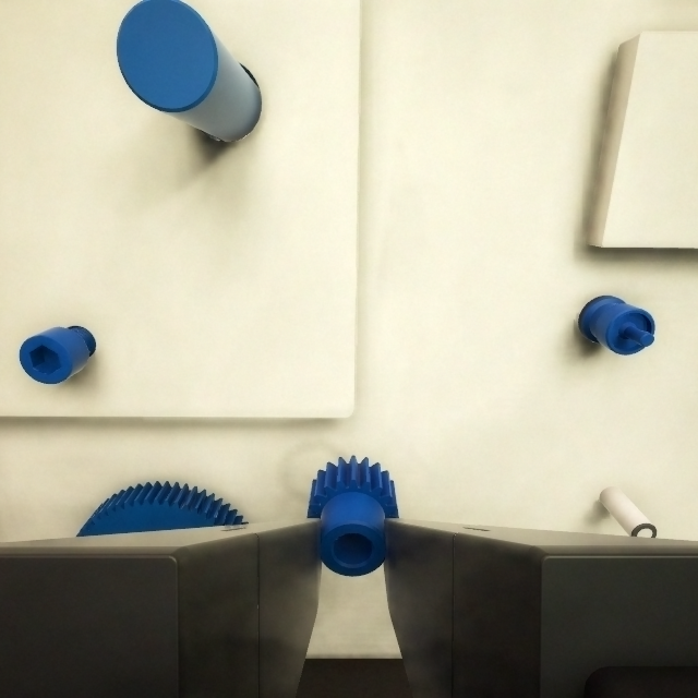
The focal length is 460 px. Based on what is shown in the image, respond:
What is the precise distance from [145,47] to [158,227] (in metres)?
0.049

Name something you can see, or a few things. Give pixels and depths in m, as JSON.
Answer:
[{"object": "small blue cylinder", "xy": [47, 348], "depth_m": 0.114}, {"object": "blue cylindrical connector", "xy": [636, 327], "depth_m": 0.123}]

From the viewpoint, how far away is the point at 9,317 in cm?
12.1

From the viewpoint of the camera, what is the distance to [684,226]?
0.120 meters

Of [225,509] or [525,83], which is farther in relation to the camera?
[225,509]

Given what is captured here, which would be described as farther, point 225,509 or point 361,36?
point 225,509

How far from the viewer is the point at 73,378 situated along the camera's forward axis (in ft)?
0.417

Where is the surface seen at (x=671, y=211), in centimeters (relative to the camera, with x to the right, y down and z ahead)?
(8.4, -3.6, 11.9)

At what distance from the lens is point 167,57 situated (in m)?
0.072

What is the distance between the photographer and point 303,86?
10.5cm

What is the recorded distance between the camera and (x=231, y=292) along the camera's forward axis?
0.393 feet

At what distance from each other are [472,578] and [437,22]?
0.123 metres

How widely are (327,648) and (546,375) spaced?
13.4 cm

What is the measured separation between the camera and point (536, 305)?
0.444 ft

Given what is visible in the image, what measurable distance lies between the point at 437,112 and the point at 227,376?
9.0cm

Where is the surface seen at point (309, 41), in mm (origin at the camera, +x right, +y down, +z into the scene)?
(-9, -69, 102)

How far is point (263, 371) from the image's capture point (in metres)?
0.127
